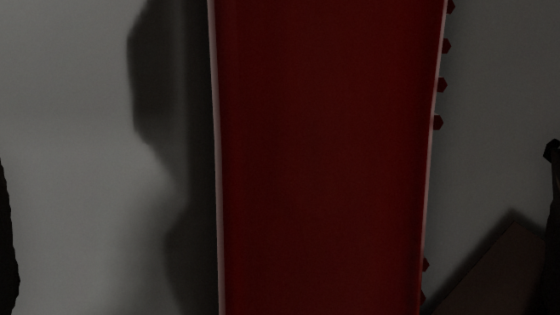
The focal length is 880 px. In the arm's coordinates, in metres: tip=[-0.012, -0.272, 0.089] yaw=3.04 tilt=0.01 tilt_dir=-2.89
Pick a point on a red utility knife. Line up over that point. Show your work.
Red utility knife: pixel (313, 84)
Spot straight below the gripper: (278, 150)
Error right in the image ~ 0.003 m
Error up in the image ~ 0.006 m
Image right, in the arm's axes = (cos(yaw), sin(yaw)) = (cos(3.04), sin(3.04)) = (-0.995, 0.101)
Image up, in the arm's axes = (-sin(yaw), cos(yaw)) = (-0.101, -0.995)
Move = error right * image right + error up * image up = 0.003 * (-0.995, 0.101) + 0.006 * (-0.101, -0.995) = (-0.004, -0.006) m
Target = tip + move = (-0.012, -0.272) + (-0.004, -0.006) = (-0.016, -0.278) m
Length of the move = sqrt((-0.004)**2 + (-0.006)**2) = 0.007 m
Lined up already (within 0.02 m)? 0.007 < 0.02, so yes
